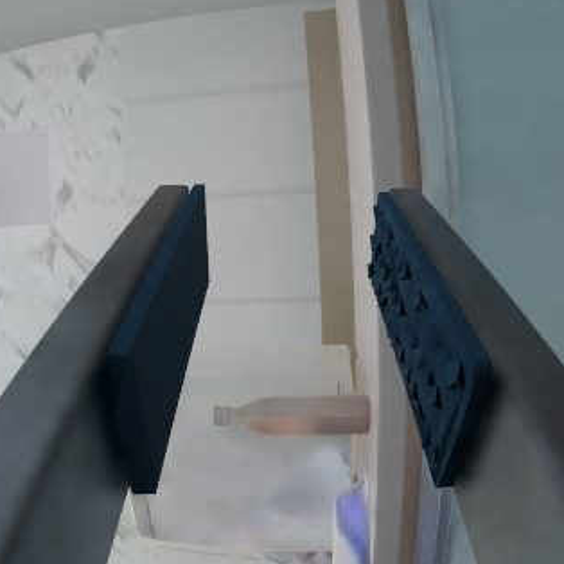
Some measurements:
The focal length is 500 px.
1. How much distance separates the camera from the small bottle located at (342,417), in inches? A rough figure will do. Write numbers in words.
twenty inches
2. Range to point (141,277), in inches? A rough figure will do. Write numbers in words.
two inches
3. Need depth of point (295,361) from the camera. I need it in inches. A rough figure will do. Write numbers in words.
twenty-eight inches
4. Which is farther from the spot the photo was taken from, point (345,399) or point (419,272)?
point (345,399)
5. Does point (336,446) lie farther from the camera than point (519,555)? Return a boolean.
true
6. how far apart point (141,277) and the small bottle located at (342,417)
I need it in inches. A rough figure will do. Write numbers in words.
eighteen inches
